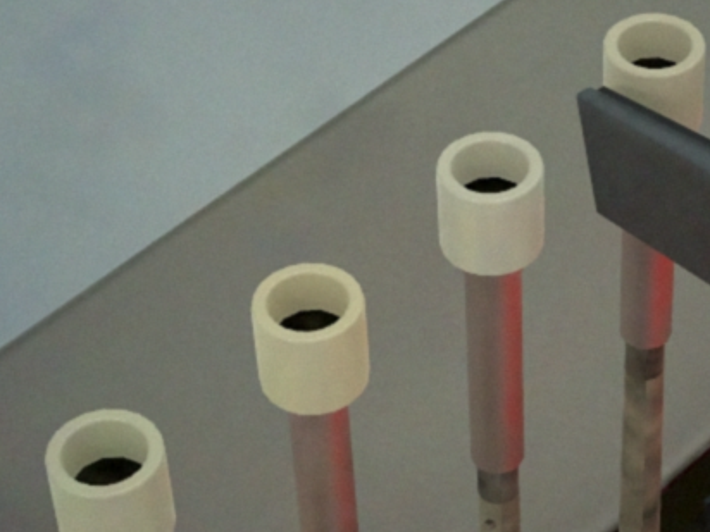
distance from camera to the tube at (512, 219)? Give it in inches. Reply in plain English. The tube at (512, 219) has a depth from the camera of 20.1 in.
Point (647, 293) or point (679, 145): which one is nearer the camera? Reply in plain English. Comparing point (647, 293) with point (679, 145), the nearer to the camera is point (679, 145).
Report the depth value at point (469, 173). Give it in inches. Reply in plain English. The scene depth at point (469, 173) is 20.6 in.
